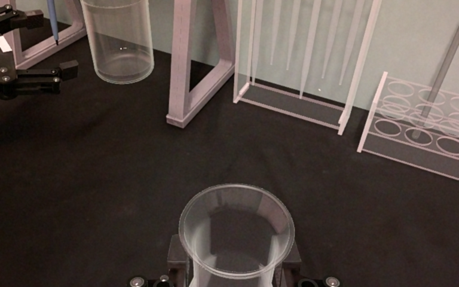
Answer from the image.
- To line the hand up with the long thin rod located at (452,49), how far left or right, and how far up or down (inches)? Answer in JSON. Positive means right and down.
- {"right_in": 10.1, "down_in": -0.7}
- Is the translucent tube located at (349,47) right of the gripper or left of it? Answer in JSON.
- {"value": "right"}
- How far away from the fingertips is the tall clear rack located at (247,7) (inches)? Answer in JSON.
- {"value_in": 15.2}
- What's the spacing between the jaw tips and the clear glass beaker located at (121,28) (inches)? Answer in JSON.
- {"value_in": 17.1}
